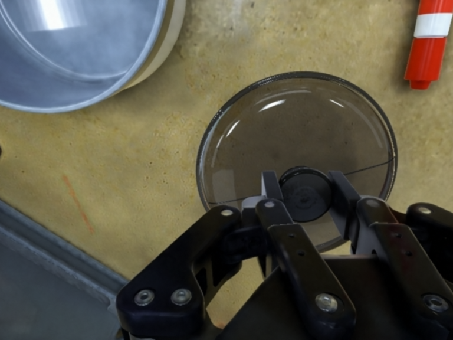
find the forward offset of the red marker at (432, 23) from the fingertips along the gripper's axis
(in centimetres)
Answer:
2.6 centimetres
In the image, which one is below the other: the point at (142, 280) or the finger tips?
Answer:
The point at (142, 280)
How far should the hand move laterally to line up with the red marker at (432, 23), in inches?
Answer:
Right 2.8 inches
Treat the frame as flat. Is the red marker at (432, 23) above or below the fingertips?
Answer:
Above
